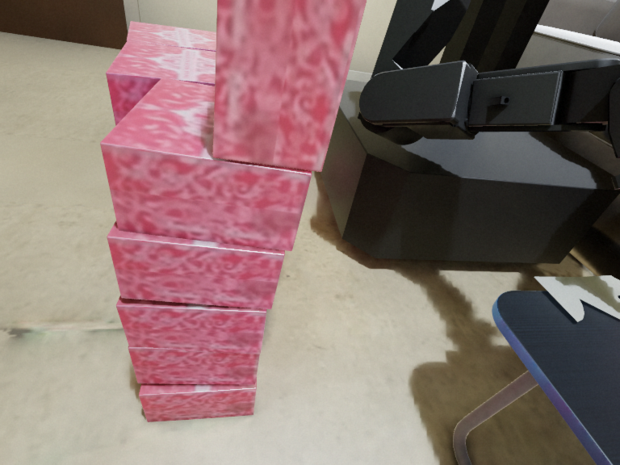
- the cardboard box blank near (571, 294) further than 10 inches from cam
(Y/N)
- Y.
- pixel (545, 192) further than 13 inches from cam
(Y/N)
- Y.
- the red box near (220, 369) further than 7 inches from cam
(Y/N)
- Y.
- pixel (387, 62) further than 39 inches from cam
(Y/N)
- N.
